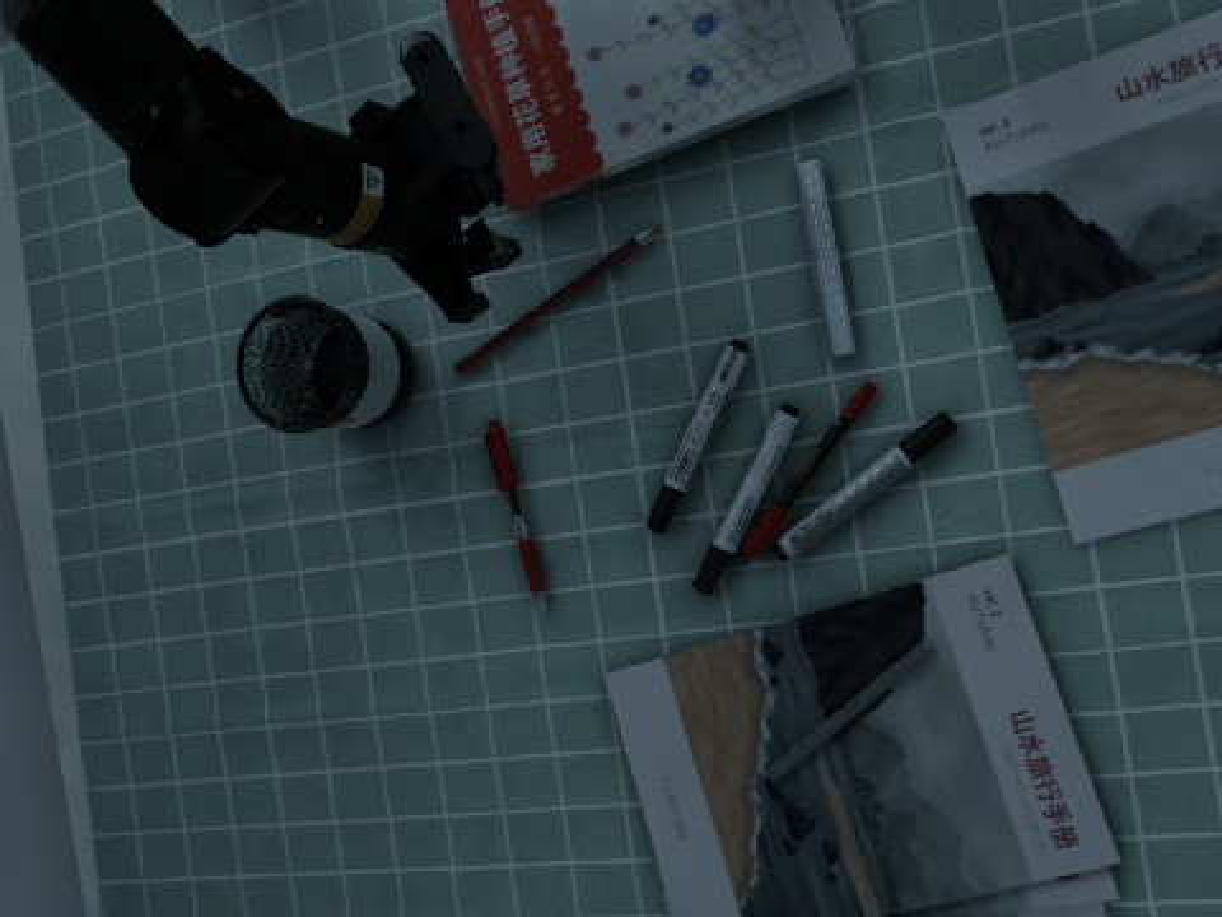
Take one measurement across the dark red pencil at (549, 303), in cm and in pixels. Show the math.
Physical span ≈ 18.0 cm
Edges: (456, 370), (659, 226)
Span in the image = √((659 − 456)² + (370 − 226)²) = 249 px
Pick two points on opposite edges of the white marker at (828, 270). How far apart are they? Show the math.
Physical span ≈ 9.0 cm
Edges: (819, 219), (844, 353)
Span in the image = √((844 − 819)² + (353 − 219)²) = 136 px
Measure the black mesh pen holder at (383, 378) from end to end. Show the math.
Physical span ≈ 12.4 cm
Edges: (237, 364), (414, 364)
Span in the image = 414 − 237 = 177 px
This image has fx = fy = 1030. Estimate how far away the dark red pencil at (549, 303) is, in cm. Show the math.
Distance = focal length × physical span / span in the image = 1030 × 18.0 / 249 = 74.5 cm
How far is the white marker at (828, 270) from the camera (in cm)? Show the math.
Distance = focal length × physical span / span in the image = 1030 × 9.0 / 136 = 68.2 cm
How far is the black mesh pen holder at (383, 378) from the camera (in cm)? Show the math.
Distance = focal length × physical span / span in the image = 1030 × 12.4 / 177 = 72.2 cm
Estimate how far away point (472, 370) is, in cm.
76.3
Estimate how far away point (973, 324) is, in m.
0.66
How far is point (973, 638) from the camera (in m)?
0.65
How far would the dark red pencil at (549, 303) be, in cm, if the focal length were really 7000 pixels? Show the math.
Distance = focal length × physical span / span in the image = 7000 × 18.0 / 249 = 506.0 cm
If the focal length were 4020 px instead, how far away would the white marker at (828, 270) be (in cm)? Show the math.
Distance = focal length × physical span / span in the image = 4020 × 9.0 / 136 = 266.0 cm
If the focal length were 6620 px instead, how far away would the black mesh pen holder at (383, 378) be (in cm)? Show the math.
Distance = focal length × physical span / span in the image = 6620 × 12.4 / 177 = 463.8 cm
